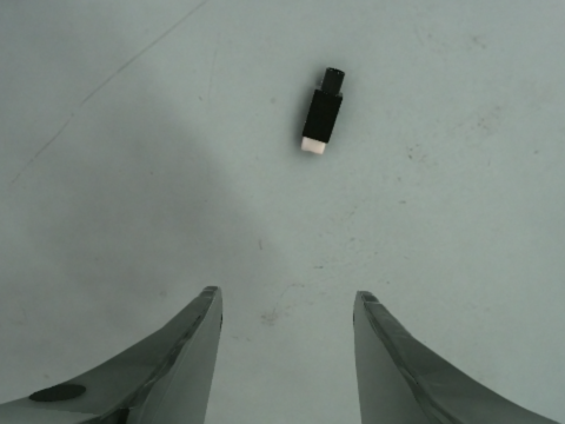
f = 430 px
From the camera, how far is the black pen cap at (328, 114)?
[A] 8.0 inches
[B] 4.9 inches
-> A
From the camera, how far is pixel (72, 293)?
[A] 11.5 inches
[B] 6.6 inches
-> A
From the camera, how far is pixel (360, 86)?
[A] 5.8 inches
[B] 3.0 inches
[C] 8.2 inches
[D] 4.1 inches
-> C
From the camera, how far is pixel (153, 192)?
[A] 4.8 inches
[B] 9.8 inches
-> B
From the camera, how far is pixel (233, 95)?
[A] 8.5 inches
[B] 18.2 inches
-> A
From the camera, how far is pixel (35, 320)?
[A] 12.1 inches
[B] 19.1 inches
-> A
